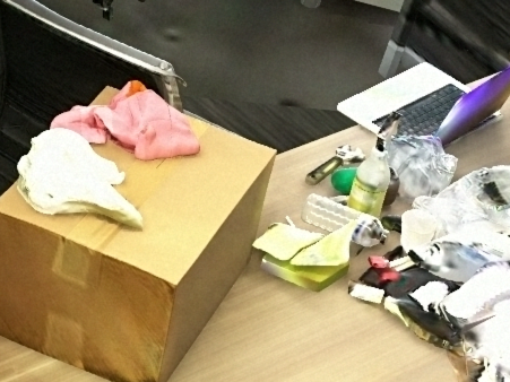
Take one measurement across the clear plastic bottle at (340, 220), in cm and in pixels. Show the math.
Actual size ≈ 16.4 cm
Edges: (303, 205), (381, 236)
Size in pixels = √((381 - 303)² + (236 - 205)²) = 84 px
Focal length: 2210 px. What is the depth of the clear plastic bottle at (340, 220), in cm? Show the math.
Depth = focal length · actual size / size in pixels = 2210 · 16.4 / 84 = 431.5 cm
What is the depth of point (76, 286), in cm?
377.7
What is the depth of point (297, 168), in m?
4.48
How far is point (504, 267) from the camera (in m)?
4.25
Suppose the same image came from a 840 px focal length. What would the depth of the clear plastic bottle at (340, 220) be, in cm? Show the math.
Depth = focal length · actual size / size in pixels = 840 · 16.4 / 84 = 164.0 cm
